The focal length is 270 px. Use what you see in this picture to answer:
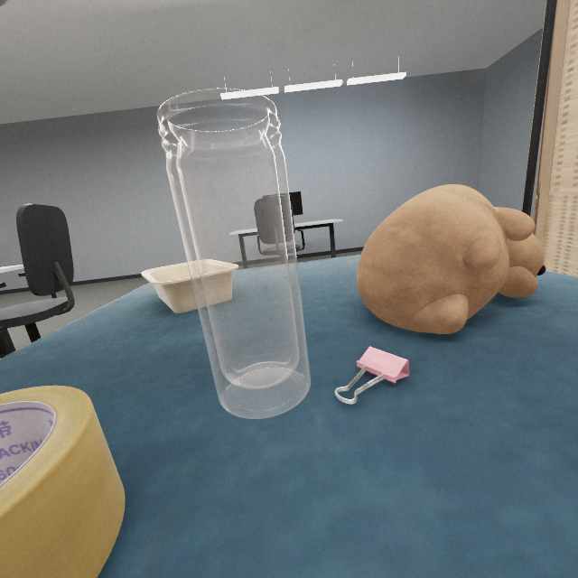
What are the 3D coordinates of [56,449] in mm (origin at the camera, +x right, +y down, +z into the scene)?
(-80, 55, 94)

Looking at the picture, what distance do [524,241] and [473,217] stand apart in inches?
3.69

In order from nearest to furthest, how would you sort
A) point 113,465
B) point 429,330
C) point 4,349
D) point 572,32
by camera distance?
point 113,465, point 429,330, point 4,349, point 572,32

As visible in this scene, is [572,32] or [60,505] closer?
[60,505]

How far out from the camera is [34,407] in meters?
0.12

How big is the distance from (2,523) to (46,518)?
0.041 ft

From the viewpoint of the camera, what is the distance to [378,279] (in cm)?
26.1

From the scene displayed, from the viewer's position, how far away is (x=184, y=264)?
0.54m

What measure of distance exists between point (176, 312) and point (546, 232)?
1.01 meters

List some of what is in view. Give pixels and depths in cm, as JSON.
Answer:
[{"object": "clear cylindrical container", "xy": [248, 291], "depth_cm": 14.2}, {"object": "brown plush toy", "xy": [457, 241], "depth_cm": 23.0}, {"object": "pink binder clip", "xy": [376, 363], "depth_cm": 19.7}]

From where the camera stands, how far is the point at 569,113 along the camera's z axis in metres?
0.70

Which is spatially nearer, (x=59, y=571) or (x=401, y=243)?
(x=59, y=571)

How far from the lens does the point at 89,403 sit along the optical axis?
11.8cm

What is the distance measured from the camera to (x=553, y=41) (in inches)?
27.69

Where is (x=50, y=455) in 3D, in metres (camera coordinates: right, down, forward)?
(-0.080, 0.056, 0.091)

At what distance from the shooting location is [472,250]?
0.22 meters

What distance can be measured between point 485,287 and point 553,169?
83.3 cm

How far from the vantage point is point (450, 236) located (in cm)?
23.3
